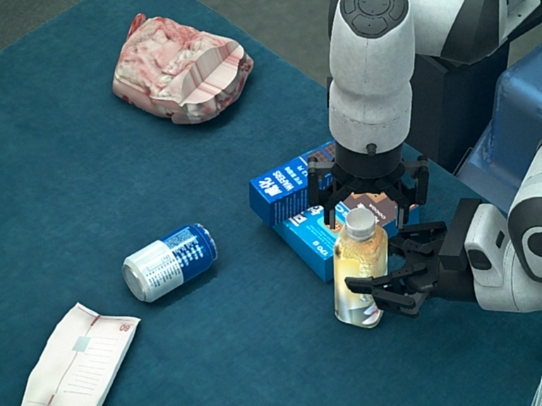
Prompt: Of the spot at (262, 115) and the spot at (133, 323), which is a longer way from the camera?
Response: The spot at (262, 115).

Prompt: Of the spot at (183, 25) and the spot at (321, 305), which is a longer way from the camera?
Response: The spot at (183, 25).

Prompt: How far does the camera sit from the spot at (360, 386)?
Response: 1.71 m.

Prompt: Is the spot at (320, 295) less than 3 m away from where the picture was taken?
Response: Yes.

